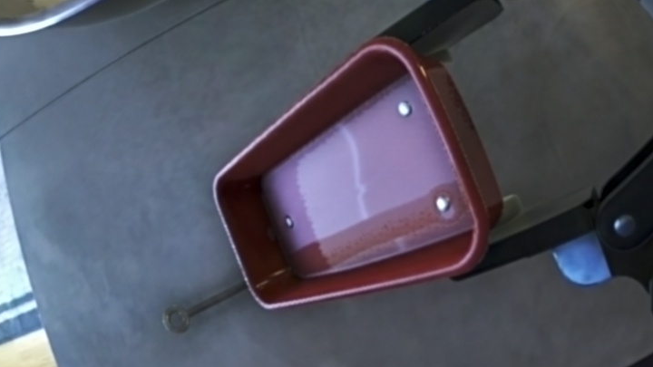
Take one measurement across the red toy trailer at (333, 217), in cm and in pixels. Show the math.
Actual size ~ 5.3 cm
Edge pixels: (307, 92), (350, 297)
Size in pixels = sqrt((350 - 307)**2 + (297 - 92)**2) = 209 px
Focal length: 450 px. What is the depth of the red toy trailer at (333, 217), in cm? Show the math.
Depth = focal length * actual size / size in pixels = 450 * 5.3 / 209 = 11.4 cm
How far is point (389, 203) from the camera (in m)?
0.117
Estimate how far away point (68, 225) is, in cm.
21.3
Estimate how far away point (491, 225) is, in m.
0.086
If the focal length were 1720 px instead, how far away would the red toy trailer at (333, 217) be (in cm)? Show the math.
Depth = focal length * actual size / size in pixels = 1720 * 5.3 / 209 = 43.6 cm
